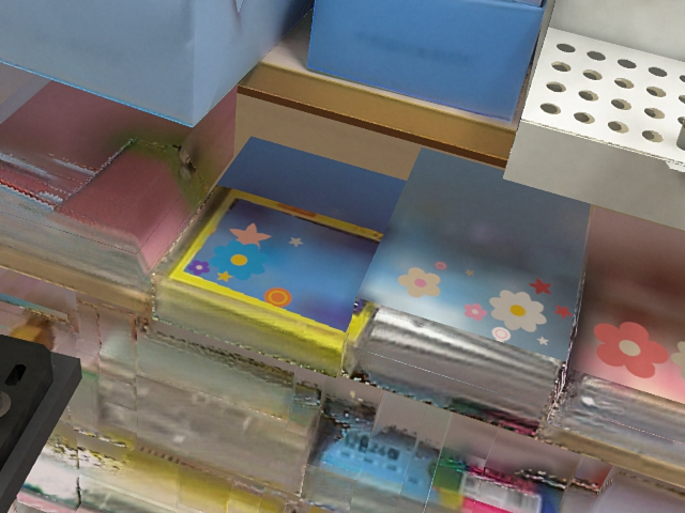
- Camera distance of the blue book at pixel column 471, row 255?
a) 69.8 cm b) 46.9 cm
- a) 69.8 cm
- How far away does the surface at column 417, row 56 sit from the point where this was shot?
a) 35.2 cm b) 23.0 cm c) 53.9 cm
- c) 53.9 cm
- What is the true 3D distance from the surface at column 346, row 174 to the surface at column 417, row 56?
a) 28.7 cm b) 49.8 cm
- a) 28.7 cm
- Find the difference in distance from the camera, the surface at column 582, row 216 versus the surface at column 635, row 210.
a) 8.2 cm b) 26.4 cm c) 47.5 cm d) 14.7 cm
- b) 26.4 cm
